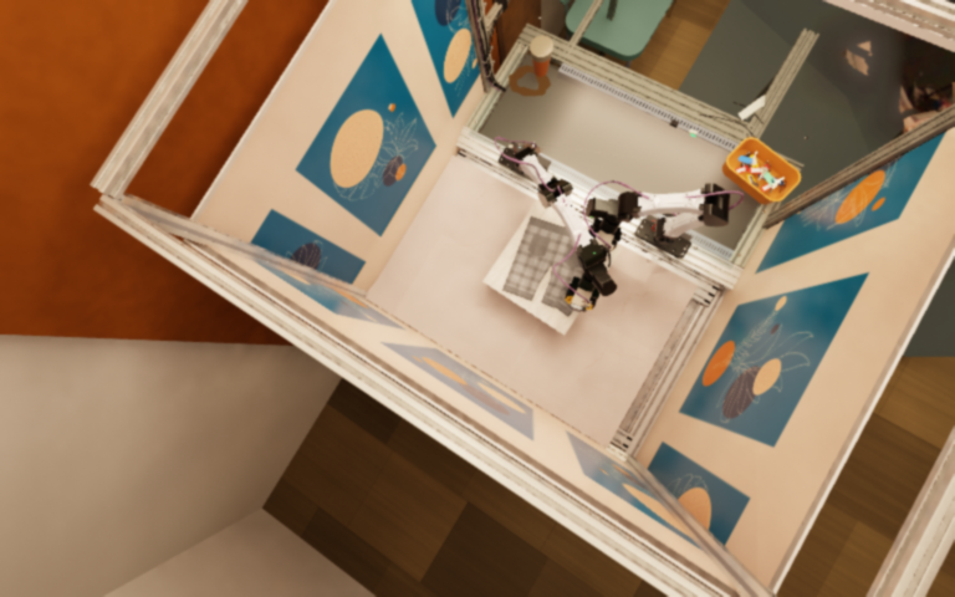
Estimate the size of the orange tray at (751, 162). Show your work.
True span ≈ 25.1 cm
Edge pixels: (733, 150), (788, 193)
Span in the image = √((788 - 733)² + (193 - 150)²) = 70 px
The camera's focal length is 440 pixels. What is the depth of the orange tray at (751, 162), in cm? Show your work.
Distance from the camera = focal length · true span / span in the image = 440 · 25.1 / 70 = 157.8 cm
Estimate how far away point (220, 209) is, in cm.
97.8
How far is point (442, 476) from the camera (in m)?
2.455
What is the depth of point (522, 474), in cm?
57.6
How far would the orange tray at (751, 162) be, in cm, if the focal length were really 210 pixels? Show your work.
Distance from the camera = focal length · true span / span in the image = 210 · 25.1 / 70 = 75.3 cm
